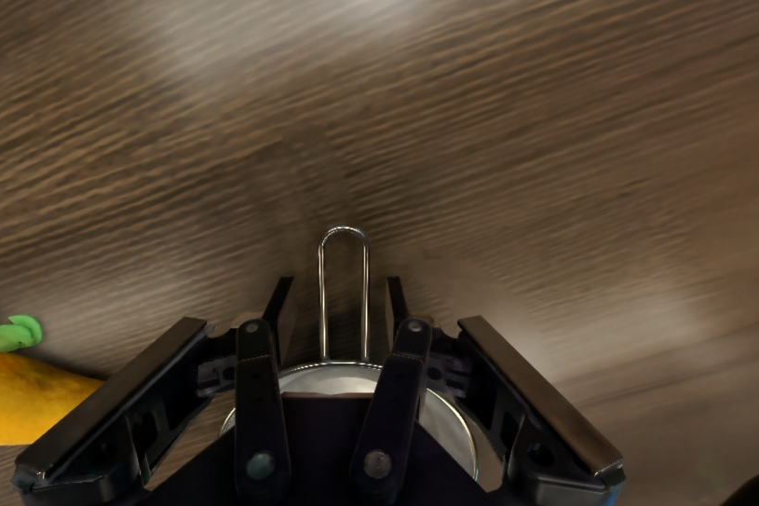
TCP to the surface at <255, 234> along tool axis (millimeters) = 9
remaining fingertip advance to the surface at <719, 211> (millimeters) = 6
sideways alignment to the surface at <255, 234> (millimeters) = left by 42
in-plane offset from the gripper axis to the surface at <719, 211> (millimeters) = right by 179 and up by 39
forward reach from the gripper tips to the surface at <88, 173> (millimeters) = 11
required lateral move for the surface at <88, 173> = left
